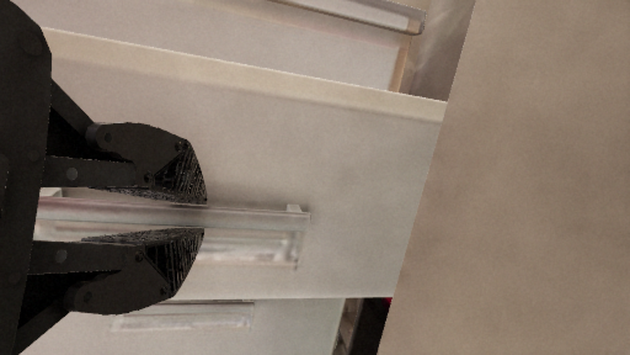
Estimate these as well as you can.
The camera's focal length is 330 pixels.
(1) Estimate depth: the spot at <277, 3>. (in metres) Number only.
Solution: 0.319
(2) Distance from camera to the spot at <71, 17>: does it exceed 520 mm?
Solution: No.
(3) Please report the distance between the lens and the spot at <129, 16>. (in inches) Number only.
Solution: 11.6
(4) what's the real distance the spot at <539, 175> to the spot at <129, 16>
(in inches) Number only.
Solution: 13.3
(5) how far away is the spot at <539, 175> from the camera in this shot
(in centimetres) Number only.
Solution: 8.0
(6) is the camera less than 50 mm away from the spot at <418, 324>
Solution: No.
